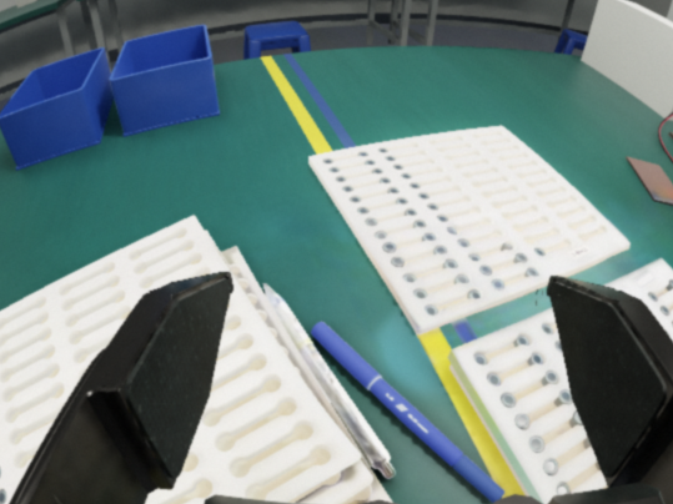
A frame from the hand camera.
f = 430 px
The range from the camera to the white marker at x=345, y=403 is 8.9 in.
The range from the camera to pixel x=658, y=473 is 2.1 in.
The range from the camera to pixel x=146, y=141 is 17.5 in.
